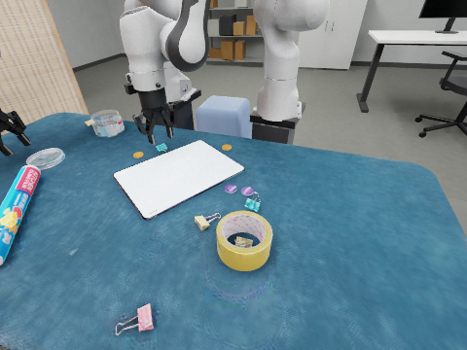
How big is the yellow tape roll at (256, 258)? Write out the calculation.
Physical size ≈ 10.9 cm
Opposite edges: (244, 211), (244, 271)
Size in pixels = 271 - 211 = 60 px
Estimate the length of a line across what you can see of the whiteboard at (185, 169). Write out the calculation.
Physical size ≈ 30.4 cm
Opposite edges: (128, 198), (221, 151)
Size in pixels = √((221 - 128)² + (198 - 151)²) = 104 px
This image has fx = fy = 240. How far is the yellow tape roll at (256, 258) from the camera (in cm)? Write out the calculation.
Depth = focal length · physical size / size in pixels = 240 · 10.9 / 60 = 43.6 cm
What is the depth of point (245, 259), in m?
0.405
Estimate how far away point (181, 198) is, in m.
0.581
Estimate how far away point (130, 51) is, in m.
0.575
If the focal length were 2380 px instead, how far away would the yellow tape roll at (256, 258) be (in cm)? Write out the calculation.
Depth = focal length · physical size / size in pixels = 2380 · 10.9 / 60 = 432.4 cm
